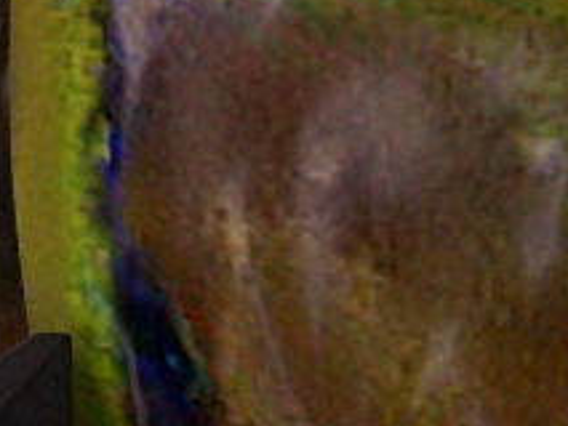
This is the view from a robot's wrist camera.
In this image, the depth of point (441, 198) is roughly 9.6 centimeters.
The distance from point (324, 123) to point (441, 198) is 0.9 centimeters.
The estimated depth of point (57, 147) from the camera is 11.2 centimeters.
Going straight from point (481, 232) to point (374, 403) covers 1.4 centimeters.
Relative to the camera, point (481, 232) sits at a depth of 9.6 centimeters.
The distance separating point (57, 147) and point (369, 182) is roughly 2.8 centimeters.
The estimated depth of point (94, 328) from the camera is 11.4 centimeters.
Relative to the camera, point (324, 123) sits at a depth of 9.7 centimeters.
